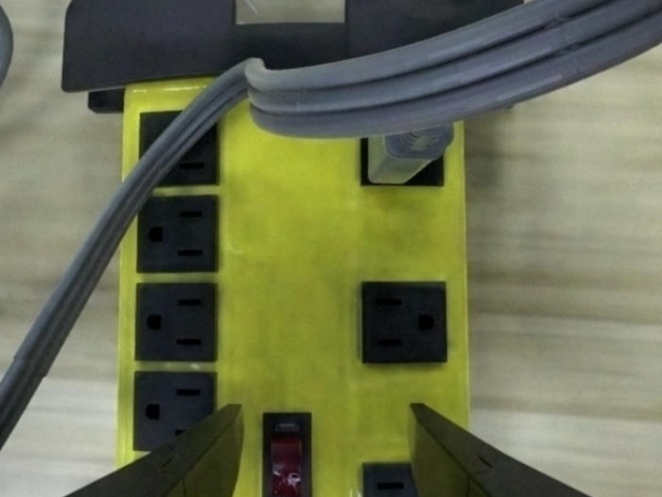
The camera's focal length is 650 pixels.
Q1. Please verify whether the lens is less than 88 mm from the gray cord seen at (627, 19).
A1. Yes

Q2. Between the spot at (522, 460) and the spot at (205, 388), which is at greater depth? Answer in a sentence.
A2. It would be the spot at (522, 460).

Q3. For the red rocker switch seen at (290, 454) and the spot at (100, 157), which is farther from the camera? Tell me briefly.
A3. The spot at (100, 157), I'd say.

